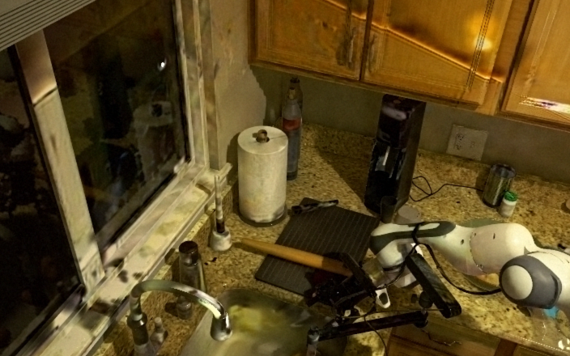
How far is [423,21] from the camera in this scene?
149.8 centimetres

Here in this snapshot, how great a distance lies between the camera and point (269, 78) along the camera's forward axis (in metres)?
2.009

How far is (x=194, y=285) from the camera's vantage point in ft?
5.201

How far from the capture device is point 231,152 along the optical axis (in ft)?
6.069

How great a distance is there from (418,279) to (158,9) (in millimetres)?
898

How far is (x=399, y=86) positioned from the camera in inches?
63.82

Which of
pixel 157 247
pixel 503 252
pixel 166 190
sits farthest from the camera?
pixel 166 190

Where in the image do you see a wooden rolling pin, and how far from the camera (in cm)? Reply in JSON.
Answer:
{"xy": [278, 252], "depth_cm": 173.0}

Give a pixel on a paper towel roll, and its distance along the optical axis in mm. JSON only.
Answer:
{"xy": [270, 197], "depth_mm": 1818}

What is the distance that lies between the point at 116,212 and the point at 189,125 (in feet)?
1.213

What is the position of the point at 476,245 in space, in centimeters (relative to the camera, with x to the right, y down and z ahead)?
(42.9, 15.2, 125.3)

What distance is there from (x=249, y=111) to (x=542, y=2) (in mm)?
948

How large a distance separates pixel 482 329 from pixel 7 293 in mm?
1231

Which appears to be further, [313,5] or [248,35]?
[248,35]

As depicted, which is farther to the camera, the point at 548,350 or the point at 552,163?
the point at 552,163

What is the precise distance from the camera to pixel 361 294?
5.033 feet

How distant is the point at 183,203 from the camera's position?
1.664 metres

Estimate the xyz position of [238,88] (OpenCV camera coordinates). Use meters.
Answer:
(-0.147, -0.283, 1.773)

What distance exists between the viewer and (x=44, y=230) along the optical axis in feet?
3.801
